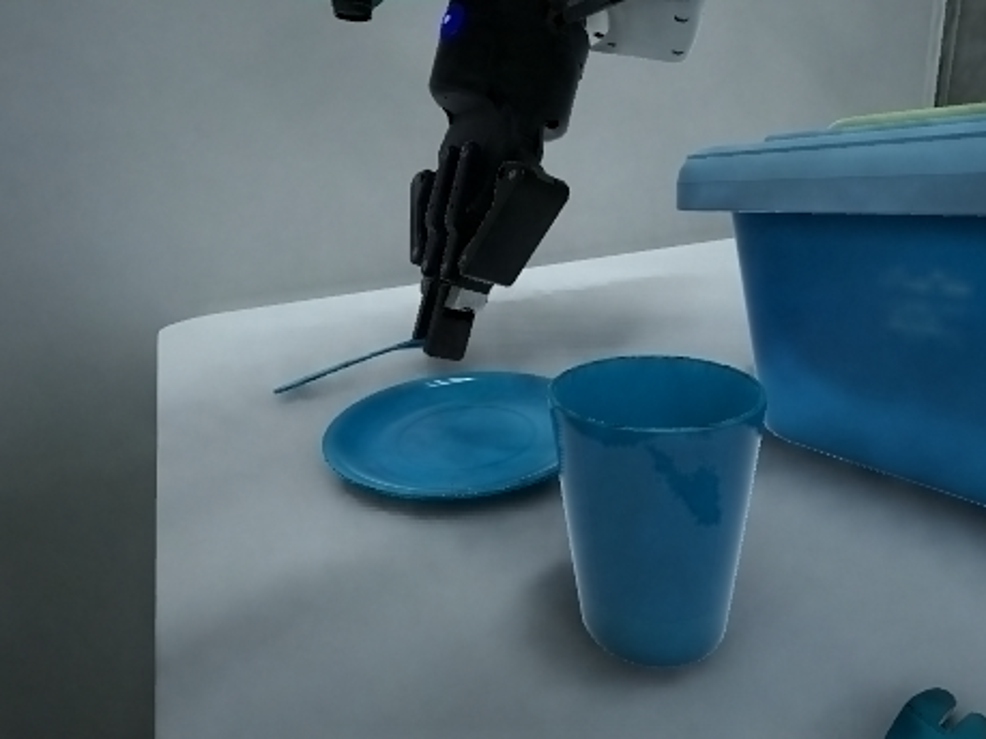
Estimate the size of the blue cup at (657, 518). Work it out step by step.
Actual span ≈ 6.3 cm
Edge pixels: (657, 354), (657, 668)
Apparent span = 668 - 354 = 314 px
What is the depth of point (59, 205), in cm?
42.2
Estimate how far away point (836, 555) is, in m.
0.144
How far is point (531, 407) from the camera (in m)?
0.237
